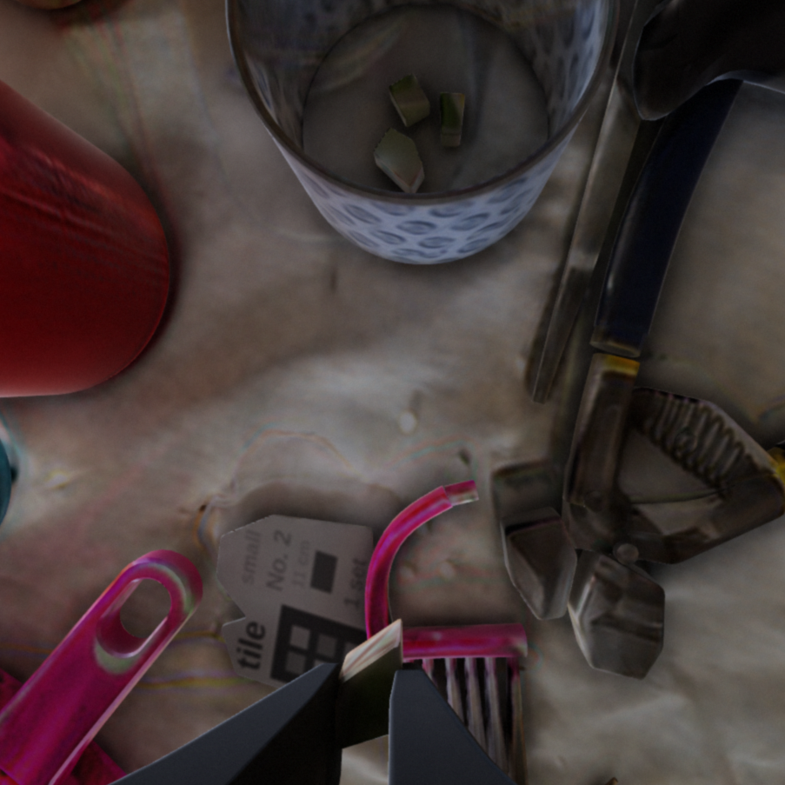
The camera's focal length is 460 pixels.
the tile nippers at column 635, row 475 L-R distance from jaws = right by 2.9 inches
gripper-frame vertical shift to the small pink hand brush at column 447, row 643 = down by 1.5 inches
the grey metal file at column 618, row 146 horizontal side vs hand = right
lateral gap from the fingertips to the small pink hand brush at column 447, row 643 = right by 0.6 inches
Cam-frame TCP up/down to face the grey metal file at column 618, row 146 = up
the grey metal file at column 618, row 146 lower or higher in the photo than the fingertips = higher
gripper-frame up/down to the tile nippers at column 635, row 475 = up by 0.6 inches
